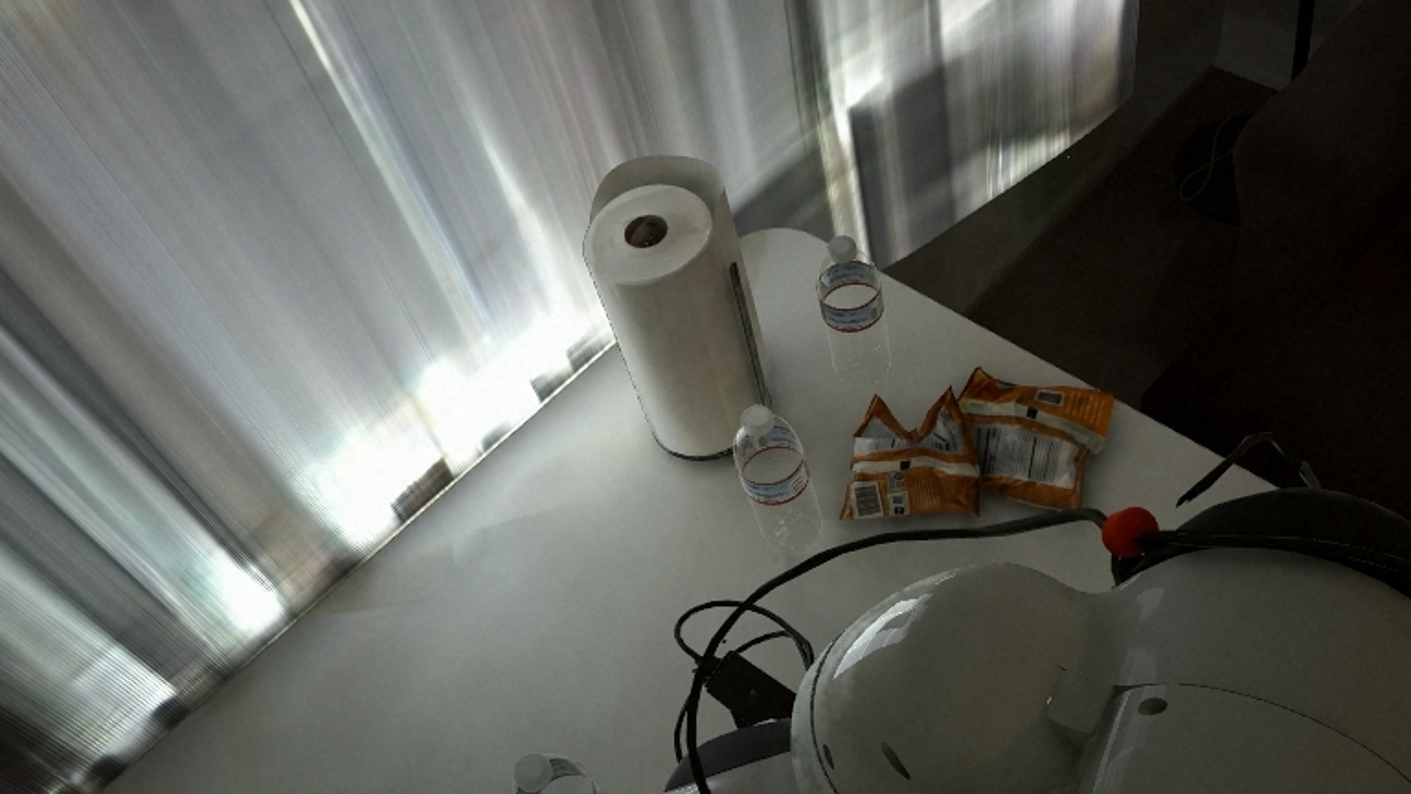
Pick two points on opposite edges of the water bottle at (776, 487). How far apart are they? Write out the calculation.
Actual span ≈ 6.1 cm
Opposite edges: (748, 498), (810, 474)
Span in pixels = √((810 - 748)² + (498 - 474)²) = 66 px
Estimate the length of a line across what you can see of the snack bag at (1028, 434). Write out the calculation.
Actual span ≈ 11.8 cm
Opposite edges: (1016, 499), (1038, 387)
Span in pixels = √((1038 - 1016)² + (499 - 387)²) = 114 px
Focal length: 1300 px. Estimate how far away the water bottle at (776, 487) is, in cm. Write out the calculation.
Depth = focal length · actual span / span in pixels = 1300 · 6.1 / 66 = 120.2 cm
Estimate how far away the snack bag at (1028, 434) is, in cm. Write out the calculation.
Depth = focal length · actual span / span in pixels = 1300 · 11.8 / 114 = 134.6 cm
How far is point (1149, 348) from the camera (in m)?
2.261
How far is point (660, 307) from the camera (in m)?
1.182
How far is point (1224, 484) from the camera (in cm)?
124.0
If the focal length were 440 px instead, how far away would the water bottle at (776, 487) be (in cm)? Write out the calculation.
Depth = focal length · actual span / span in pixels = 440 · 6.1 / 66 = 40.7 cm
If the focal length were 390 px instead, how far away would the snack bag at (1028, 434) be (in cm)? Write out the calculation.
Depth = focal length · actual span / span in pixels = 390 · 11.8 / 114 = 40.4 cm
